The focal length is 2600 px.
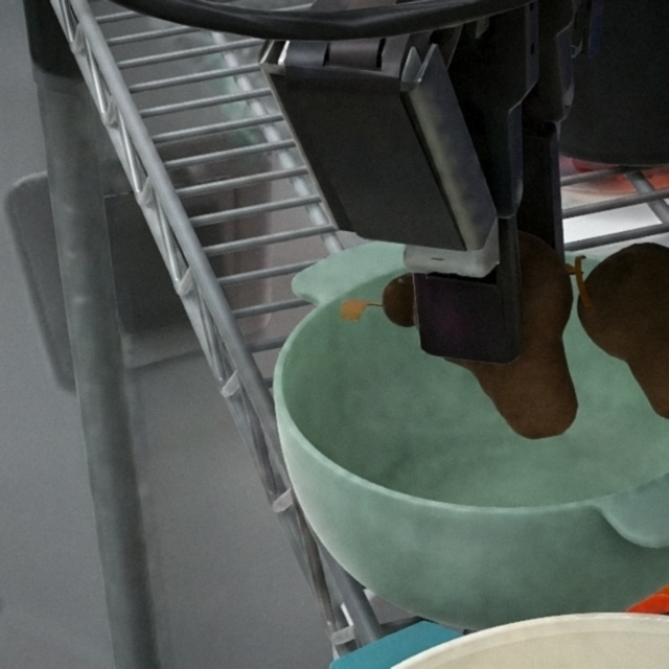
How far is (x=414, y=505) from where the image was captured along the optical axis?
0.602 metres

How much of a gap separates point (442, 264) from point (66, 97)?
690 millimetres

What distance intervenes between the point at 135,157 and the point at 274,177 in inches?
2.50

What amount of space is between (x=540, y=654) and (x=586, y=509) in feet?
0.163

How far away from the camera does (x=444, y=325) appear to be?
54.5 centimetres

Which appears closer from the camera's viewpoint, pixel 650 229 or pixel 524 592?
pixel 524 592

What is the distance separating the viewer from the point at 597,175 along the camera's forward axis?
84.0 cm

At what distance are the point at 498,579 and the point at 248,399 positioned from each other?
0.154 metres

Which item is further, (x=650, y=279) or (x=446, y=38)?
(x=650, y=279)

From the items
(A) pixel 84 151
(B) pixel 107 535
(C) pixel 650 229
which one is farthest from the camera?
(B) pixel 107 535

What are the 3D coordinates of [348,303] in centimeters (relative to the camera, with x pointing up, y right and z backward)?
(0.7, 0.3, -55.8)

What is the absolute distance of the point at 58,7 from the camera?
1.018 metres

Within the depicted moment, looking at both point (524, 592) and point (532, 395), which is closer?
point (532, 395)

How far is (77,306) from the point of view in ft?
4.103

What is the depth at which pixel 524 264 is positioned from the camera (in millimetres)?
545

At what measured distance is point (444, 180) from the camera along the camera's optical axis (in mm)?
482

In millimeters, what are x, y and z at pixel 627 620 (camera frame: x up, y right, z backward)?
(-61, 63, -555)

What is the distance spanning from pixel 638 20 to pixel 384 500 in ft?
0.826

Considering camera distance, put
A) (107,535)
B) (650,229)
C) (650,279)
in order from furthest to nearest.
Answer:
1. (107,535)
2. (650,229)
3. (650,279)

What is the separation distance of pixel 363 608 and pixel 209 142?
0.637 meters

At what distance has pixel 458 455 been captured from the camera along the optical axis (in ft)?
2.298

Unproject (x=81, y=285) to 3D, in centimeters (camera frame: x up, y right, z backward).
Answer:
(2.3, -12.1, -124.3)

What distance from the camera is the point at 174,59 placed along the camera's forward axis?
3.064 ft
